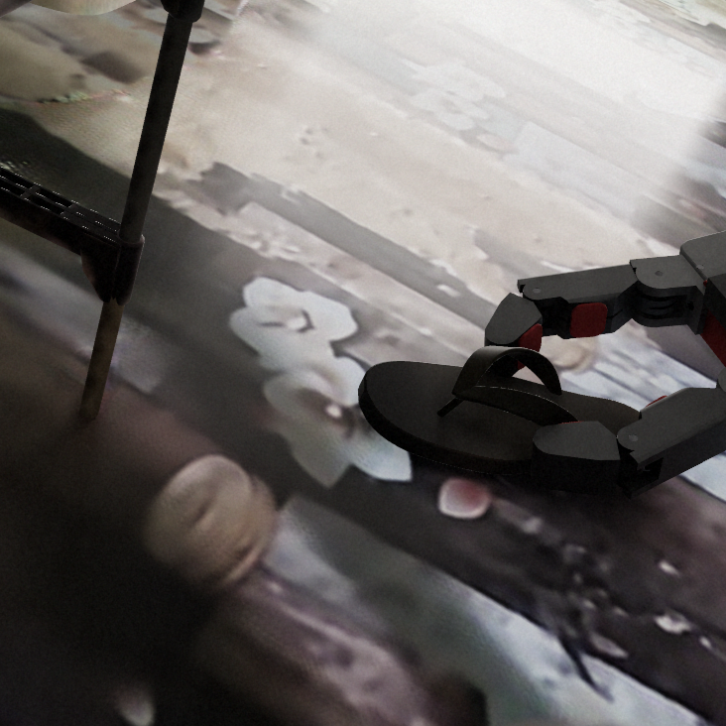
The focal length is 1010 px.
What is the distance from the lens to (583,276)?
2.603ft

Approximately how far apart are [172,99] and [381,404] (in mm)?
281

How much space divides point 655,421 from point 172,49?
16.05 inches

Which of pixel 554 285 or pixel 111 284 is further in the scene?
pixel 554 285

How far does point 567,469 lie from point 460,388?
8.9 centimetres

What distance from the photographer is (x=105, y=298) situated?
1.795 ft

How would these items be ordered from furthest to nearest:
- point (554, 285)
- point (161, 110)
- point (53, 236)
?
point (554, 285), point (53, 236), point (161, 110)

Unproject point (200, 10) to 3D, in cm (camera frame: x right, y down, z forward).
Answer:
(-7.2, -15.7, 44.7)

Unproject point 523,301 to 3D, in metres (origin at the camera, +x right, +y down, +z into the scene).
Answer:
(0.122, -0.048, 0.781)

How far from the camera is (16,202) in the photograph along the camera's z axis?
0.526m

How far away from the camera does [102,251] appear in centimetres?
52.5

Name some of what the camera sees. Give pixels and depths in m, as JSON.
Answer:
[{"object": "shoe rack", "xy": [42, 212], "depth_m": 0.524}, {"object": "dark flip flop", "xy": [401, 402], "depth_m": 0.698}]

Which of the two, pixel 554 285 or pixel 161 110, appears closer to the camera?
pixel 161 110

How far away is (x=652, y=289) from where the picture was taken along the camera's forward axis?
30.74 inches

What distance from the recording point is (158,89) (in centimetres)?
47.0

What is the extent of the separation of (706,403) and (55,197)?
1.455ft

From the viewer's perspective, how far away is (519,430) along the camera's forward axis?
2.397 feet

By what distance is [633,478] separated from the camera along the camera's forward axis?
696 mm
